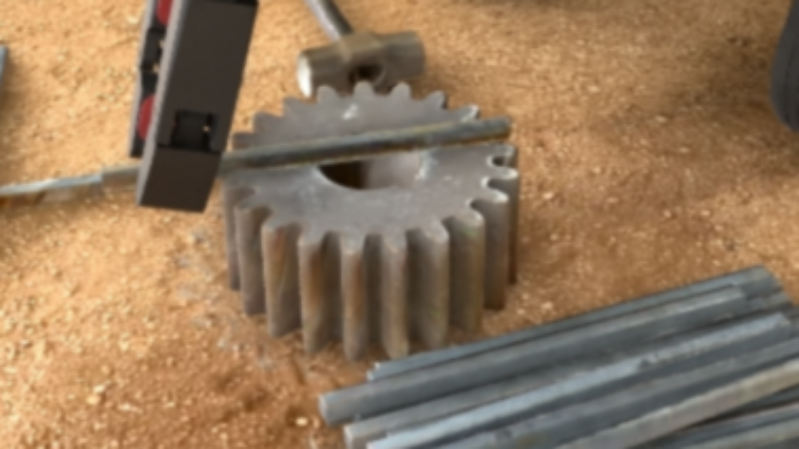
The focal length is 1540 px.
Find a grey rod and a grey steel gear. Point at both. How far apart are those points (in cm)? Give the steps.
Grey rod: pixel (658, 397), depth ≈ 81.3 cm
Grey steel gear: pixel (422, 213), depth ≈ 87.9 cm
Gap in the image plane ≈ 14.8 cm
Depth gap = 87.9 - 81.3 = 6.6 cm
Distance = sqrt(gap in the image plane^2 + depth gap^2) = sqrt(14.8^2 + 6.6^2) = 16.2 cm
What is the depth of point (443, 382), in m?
0.83
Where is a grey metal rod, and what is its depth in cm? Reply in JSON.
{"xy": [264, 157], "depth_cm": 91.7}
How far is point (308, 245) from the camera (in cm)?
86.0
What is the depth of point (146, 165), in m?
0.87
